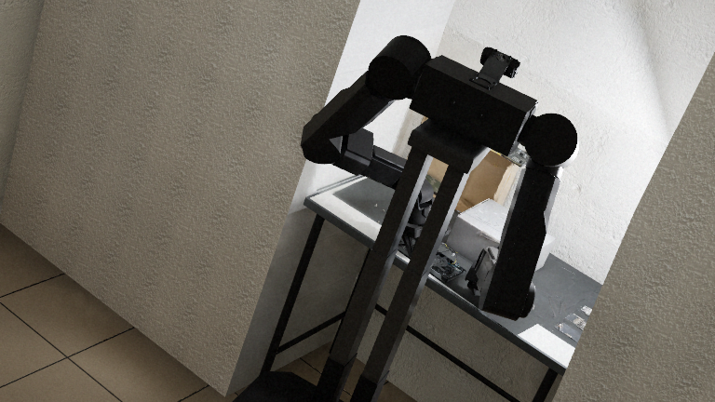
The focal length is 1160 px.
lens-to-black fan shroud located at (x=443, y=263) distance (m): 3.16
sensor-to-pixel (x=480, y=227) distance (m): 3.23
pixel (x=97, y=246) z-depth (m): 3.75
